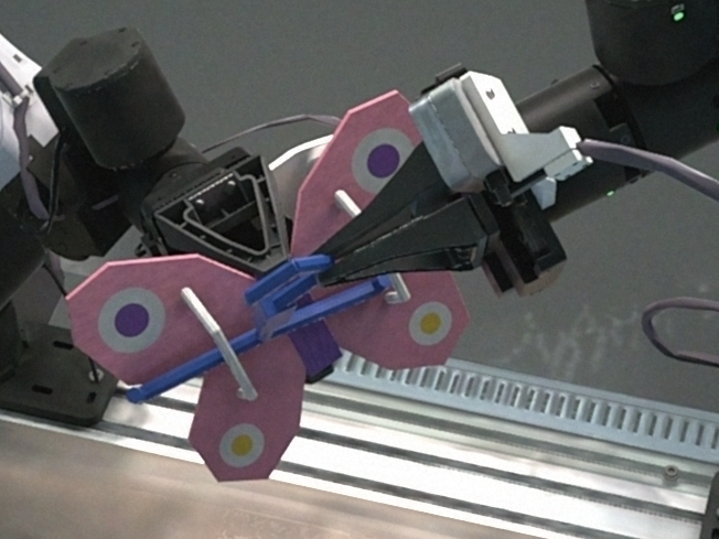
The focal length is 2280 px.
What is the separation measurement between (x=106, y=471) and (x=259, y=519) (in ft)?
0.367

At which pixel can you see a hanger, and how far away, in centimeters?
[277,316], 106.9 centimeters

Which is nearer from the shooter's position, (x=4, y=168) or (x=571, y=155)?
(x=571, y=155)

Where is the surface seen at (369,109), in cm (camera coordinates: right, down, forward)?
(0.5, -7.9, 112.2)

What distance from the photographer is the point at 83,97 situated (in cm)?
122.4

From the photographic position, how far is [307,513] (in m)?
1.496

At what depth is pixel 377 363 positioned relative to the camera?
3.846ft

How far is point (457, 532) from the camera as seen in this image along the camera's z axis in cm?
148.2

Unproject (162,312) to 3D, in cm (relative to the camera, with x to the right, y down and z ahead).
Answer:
(-9.7, 2.1, 111.5)

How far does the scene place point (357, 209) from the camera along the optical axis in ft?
3.647

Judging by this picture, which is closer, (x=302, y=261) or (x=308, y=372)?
(x=302, y=261)

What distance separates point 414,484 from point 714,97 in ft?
1.780

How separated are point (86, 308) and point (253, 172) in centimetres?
13.2

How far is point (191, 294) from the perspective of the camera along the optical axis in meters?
1.103

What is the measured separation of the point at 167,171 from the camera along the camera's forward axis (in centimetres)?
125.9

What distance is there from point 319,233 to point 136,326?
10.3cm

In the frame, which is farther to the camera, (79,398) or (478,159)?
(79,398)

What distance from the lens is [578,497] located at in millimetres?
1512
